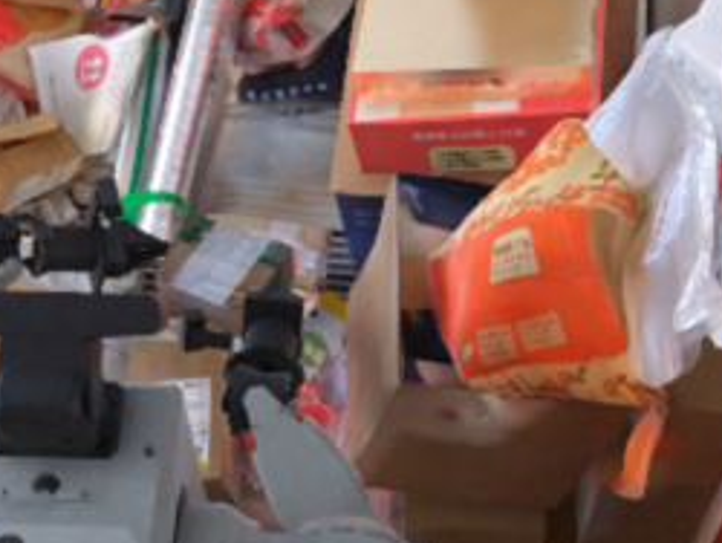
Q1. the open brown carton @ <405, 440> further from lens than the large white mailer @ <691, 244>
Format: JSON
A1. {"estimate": true}

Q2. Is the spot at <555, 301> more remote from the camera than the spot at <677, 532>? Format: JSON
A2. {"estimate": false}

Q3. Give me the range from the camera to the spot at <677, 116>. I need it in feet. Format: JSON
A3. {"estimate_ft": 4.6}

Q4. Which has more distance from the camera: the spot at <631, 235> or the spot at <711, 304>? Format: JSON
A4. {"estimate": "spot at <631, 235>"}

